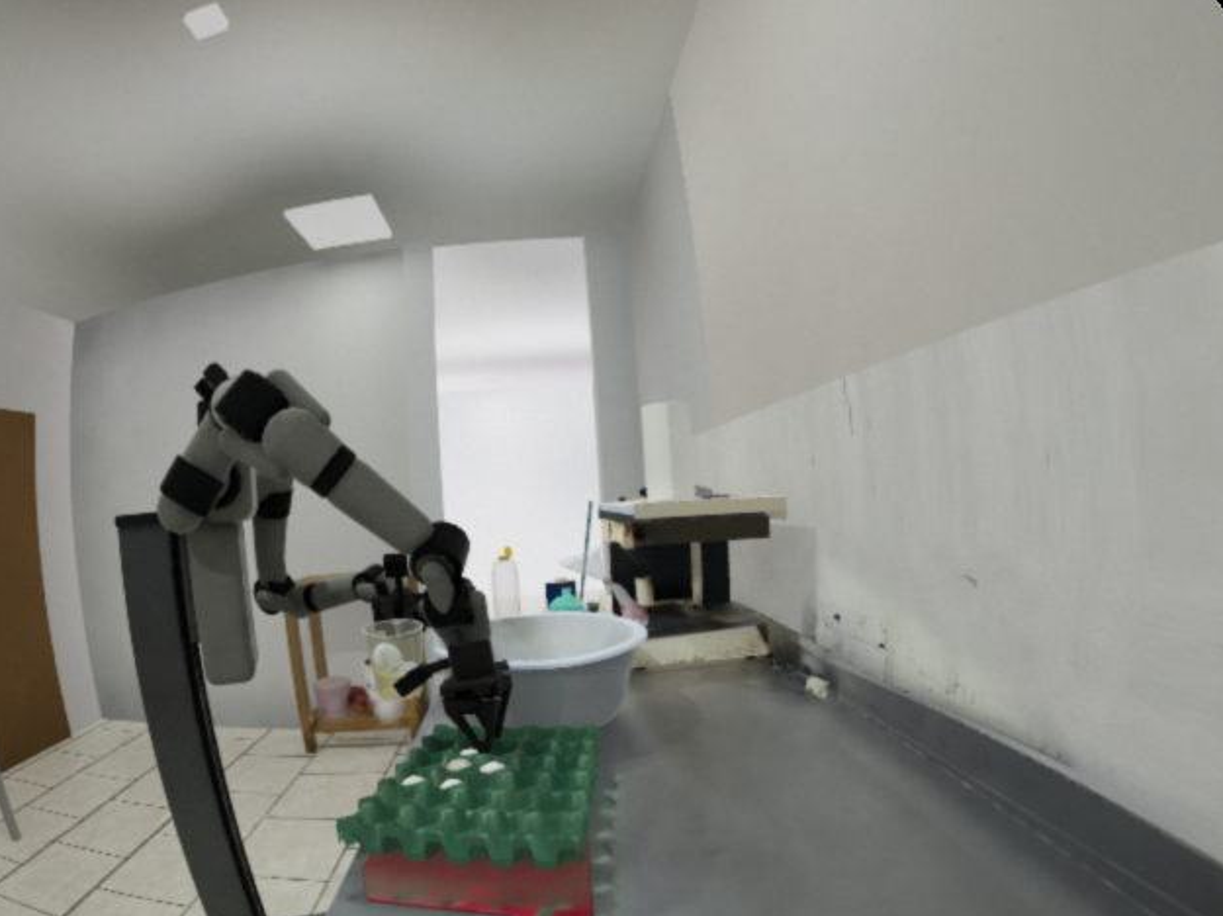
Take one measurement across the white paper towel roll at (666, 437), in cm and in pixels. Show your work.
Physical size: about 19.7 cm
Edge pixels: (664, 403), (671, 500)
Size in pixels = sqrt((671 - 664)^2 + (500 - 403)^2) = 97 px
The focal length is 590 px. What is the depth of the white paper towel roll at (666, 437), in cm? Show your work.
Distance = focal length * physical size / size in pixels = 590 * 19.7 / 97 = 119.8 cm
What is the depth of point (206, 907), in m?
0.894
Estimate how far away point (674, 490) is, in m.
1.165
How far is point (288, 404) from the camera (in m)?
0.614
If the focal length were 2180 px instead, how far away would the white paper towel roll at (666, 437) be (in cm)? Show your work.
Distance = focal length * physical size / size in pixels = 2180 * 19.7 / 97 = 442.7 cm
